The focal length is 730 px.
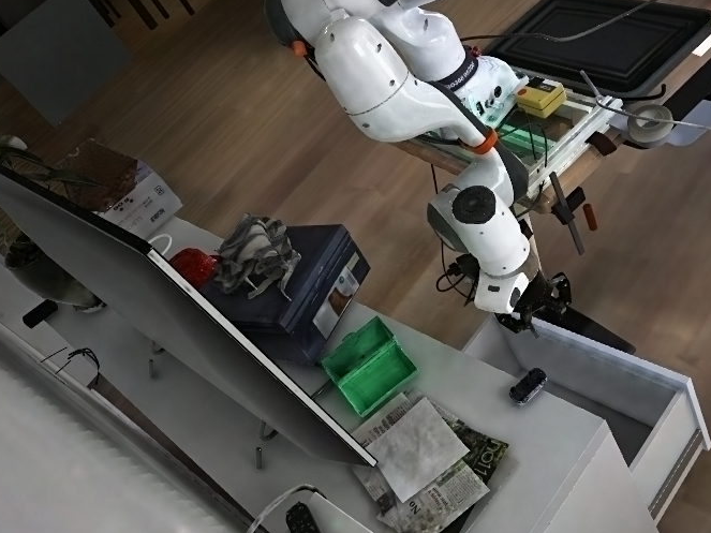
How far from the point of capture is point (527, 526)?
1065mm

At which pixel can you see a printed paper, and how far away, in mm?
(394, 414), 1301 mm

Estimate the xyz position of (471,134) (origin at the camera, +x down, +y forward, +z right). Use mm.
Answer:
(-204, 1119, 179)

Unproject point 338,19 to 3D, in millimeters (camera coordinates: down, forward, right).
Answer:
(-339, 1009, -23)

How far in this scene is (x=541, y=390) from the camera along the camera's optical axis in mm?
1204

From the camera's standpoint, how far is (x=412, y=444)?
1.220 metres

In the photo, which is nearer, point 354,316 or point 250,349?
point 250,349

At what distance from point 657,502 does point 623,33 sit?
3.225 feet

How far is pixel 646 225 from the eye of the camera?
2.113m

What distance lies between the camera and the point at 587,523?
1.167m

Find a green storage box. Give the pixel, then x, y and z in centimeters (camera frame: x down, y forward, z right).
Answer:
[360, 372], at (19.7, 136.7, 1.1)

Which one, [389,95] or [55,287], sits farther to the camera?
[55,287]

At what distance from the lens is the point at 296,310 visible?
56.84 inches

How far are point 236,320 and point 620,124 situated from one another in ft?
2.770

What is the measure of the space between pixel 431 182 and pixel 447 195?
1.604 meters

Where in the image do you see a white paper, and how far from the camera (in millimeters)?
(438, 448), 1187 millimeters

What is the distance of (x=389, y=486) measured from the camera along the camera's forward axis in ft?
3.950

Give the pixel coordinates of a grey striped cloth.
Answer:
(255, 231)

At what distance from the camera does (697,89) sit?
1498 mm

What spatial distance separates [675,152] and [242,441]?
1.623 metres

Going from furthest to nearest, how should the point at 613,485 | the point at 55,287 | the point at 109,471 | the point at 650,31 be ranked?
the point at 55,287
the point at 650,31
the point at 613,485
the point at 109,471
